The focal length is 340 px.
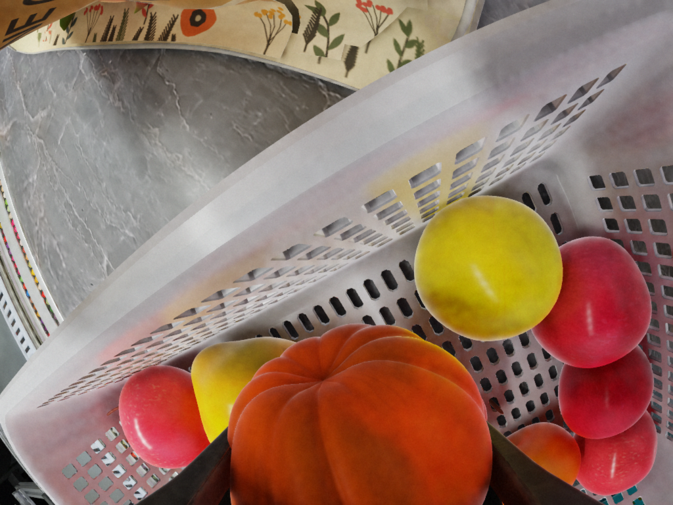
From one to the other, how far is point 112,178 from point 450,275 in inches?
7.79

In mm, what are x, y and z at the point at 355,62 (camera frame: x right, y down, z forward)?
(8, -85, 134)

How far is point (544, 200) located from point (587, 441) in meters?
0.13

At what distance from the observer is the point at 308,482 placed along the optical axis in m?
0.05

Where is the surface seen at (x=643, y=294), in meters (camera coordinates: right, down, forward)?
(0.117, 0.016, 0.089)

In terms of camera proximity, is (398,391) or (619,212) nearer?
(398,391)

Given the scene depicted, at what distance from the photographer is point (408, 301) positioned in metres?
0.16

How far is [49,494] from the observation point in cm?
10.5

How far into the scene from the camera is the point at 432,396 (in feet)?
0.20

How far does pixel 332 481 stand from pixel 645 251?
7.83 inches

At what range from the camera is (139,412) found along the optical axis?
0.444 ft

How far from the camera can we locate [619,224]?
0.11 m

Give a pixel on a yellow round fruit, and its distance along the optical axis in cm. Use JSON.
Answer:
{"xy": [512, 250], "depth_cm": 9.0}

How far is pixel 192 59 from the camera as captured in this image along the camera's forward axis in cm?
15.2

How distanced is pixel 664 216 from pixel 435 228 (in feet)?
0.30

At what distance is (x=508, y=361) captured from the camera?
15.5 cm

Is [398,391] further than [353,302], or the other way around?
[353,302]

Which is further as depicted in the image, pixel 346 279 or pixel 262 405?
pixel 346 279
